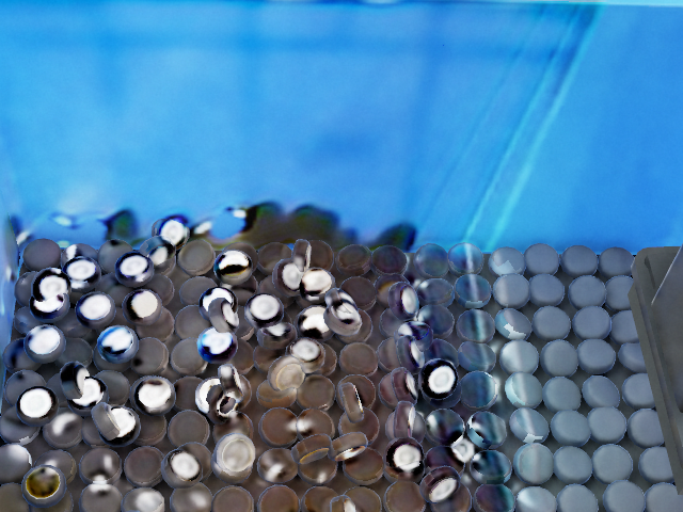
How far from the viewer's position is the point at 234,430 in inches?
39.33

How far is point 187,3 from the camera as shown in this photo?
879mm

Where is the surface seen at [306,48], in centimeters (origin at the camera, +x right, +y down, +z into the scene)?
(-2.6, -15.4, 91.9)

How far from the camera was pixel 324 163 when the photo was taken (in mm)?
1028

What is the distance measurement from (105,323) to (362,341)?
21.8 cm

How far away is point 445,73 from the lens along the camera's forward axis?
94.5 cm

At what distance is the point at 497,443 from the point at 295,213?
26.4cm

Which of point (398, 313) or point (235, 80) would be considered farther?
point (398, 313)

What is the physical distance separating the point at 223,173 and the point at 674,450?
75.8cm

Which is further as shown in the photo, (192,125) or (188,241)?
(188,241)

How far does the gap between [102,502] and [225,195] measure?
276 mm

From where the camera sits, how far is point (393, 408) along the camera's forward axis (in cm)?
103.0

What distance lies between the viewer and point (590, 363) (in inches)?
41.57

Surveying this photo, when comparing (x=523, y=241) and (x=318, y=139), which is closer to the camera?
(x=318, y=139)

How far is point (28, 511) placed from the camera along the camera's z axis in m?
0.956

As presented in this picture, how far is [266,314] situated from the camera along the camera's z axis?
104.7 cm

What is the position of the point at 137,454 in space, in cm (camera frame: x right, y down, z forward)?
(-16.2, 15.8, 98.3)
